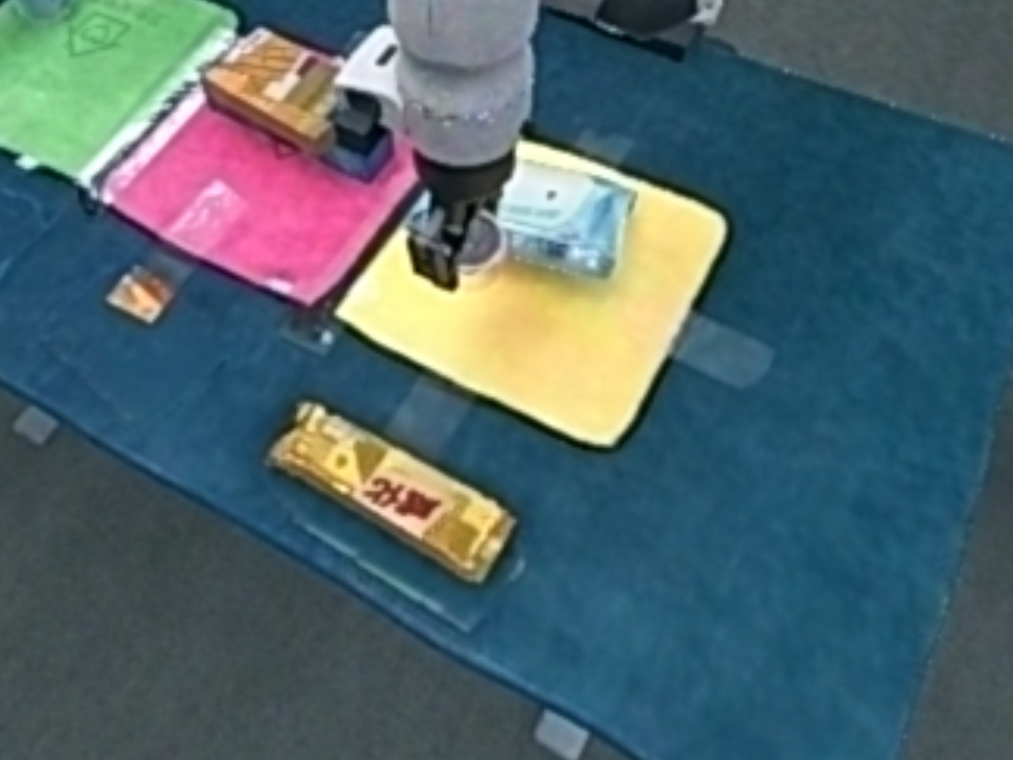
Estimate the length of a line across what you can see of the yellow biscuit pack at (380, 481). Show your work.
Physical size ~ 20.7 cm
Edge pixels: (284, 425), (496, 550)
Size in the image = sqrt((496 - 284)**2 + (550 - 425)**2) = 246 px
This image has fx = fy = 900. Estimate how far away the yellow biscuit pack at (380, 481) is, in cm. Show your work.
Distance from the camera = focal length * physical size / size in the image = 900 * 20.7 / 246 = 75.7 cm
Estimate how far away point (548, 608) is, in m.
0.695
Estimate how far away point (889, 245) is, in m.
0.862
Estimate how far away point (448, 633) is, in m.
0.688
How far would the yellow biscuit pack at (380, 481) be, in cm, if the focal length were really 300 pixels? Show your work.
Distance from the camera = focal length * physical size / size in the image = 300 * 20.7 / 246 = 25.2 cm
